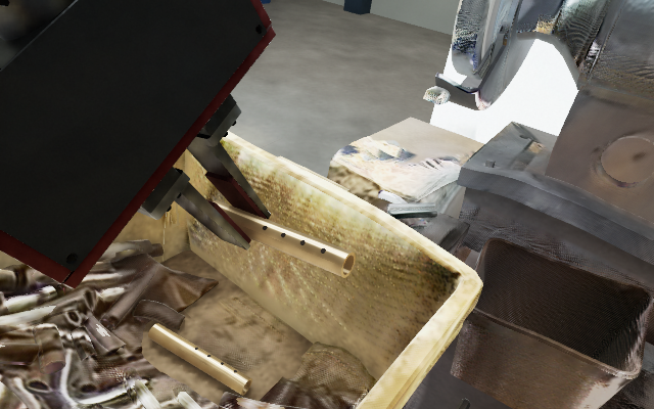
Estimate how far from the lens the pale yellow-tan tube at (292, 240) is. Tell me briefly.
Maybe 25.9 centimetres.

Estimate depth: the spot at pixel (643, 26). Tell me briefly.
Estimated at 44.6 centimetres.

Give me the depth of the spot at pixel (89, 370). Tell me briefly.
Roughly 35.7 centimetres.

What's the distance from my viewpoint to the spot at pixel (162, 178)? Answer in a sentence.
I'd say 20.9 centimetres.

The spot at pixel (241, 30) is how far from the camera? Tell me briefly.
Looks like 22.3 centimetres.

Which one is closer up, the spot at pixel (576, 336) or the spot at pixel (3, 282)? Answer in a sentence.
The nearer one is the spot at pixel (3, 282).

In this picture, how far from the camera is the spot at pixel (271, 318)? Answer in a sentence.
Its depth is about 45.3 centimetres.

